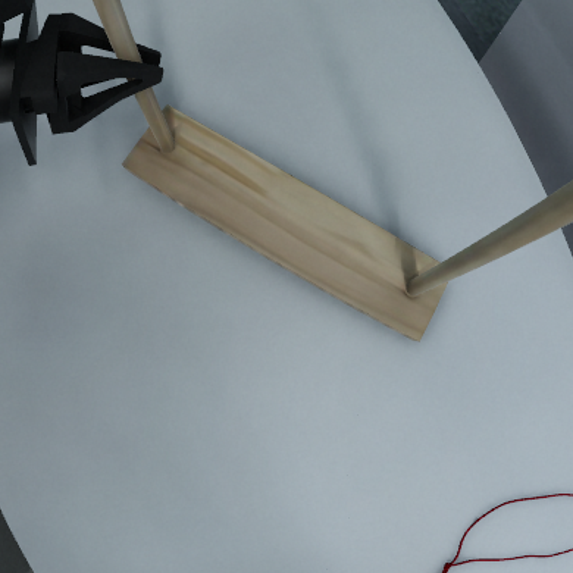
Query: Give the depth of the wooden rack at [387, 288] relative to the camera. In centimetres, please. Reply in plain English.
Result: It's roughly 36.5 centimetres from the lens.
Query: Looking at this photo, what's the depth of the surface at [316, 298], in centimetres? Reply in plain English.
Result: The surface at [316, 298] sits about 38.7 centimetres away.
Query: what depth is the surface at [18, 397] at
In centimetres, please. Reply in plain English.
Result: It's about 38.1 centimetres away.
